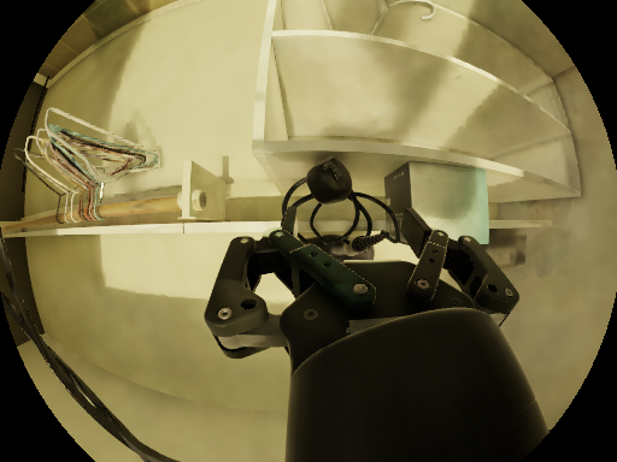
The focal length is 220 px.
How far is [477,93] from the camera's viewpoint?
27.4 centimetres

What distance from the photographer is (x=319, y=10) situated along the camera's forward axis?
0.912ft

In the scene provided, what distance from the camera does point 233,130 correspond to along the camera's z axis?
2.011 feet

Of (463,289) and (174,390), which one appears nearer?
(463,289)

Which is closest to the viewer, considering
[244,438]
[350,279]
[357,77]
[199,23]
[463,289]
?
[350,279]

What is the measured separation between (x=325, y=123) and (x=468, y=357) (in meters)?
0.57

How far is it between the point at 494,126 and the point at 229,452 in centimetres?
131.2

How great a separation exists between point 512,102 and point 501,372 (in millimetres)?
553

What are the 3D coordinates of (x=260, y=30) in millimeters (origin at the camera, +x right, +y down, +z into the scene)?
(-190, -802, 586)

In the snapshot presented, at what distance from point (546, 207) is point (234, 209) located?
3.291 ft

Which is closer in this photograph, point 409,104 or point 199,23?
point 409,104

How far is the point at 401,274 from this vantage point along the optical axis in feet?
0.29

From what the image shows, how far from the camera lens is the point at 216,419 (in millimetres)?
587

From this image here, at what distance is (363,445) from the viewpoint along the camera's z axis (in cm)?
2.2

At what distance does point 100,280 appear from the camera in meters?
0.62

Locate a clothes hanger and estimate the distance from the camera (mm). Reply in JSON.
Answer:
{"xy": [98, 176], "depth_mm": 358}

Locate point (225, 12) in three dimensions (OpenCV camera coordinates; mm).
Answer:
(-375, -993, 568)

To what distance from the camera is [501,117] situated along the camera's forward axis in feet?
1.07
